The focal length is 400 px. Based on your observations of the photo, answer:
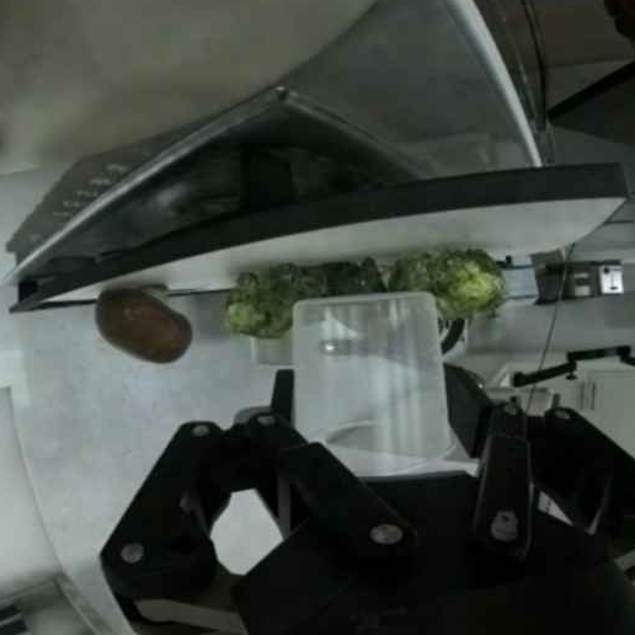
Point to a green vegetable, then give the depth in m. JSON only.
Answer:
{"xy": [485, 283], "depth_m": 0.178}

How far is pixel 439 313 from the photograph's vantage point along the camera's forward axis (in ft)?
0.64

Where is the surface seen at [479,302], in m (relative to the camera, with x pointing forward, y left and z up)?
(0.194, -0.082, 0.008)

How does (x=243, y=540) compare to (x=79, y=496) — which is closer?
(x=79, y=496)

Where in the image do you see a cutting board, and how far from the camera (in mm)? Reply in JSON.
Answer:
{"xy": [442, 207], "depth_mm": 106}

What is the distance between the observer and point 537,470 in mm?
115

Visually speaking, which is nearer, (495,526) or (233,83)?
(495,526)

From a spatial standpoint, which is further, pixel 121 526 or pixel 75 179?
pixel 75 179

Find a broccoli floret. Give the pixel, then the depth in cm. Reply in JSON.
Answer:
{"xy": [254, 307], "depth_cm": 20.4}

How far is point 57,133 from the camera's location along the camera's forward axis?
4.14 inches

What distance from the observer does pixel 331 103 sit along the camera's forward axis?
0.15 metres

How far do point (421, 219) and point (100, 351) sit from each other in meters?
0.62

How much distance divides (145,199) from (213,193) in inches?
2.51

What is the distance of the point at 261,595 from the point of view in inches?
2.42

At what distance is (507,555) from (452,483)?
31mm

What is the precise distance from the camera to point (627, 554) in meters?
0.07

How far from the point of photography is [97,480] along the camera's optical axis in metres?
0.57

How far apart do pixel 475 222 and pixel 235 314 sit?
0.391 ft

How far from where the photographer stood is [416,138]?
0.19m

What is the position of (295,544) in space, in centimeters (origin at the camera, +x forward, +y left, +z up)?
(7.5, 0.4, -4.7)
